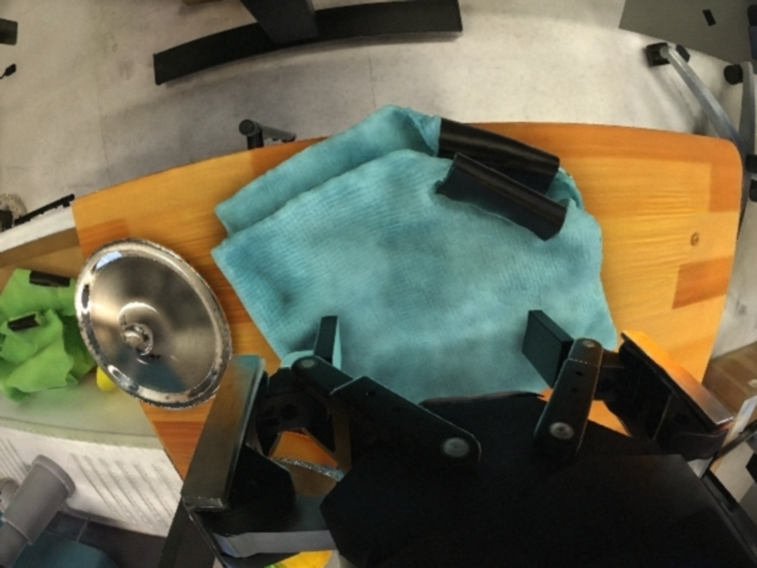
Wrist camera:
Fingertips: closer than 110 mm to the black bar handle located at x=257, y=131? Reply YES or NO.

NO

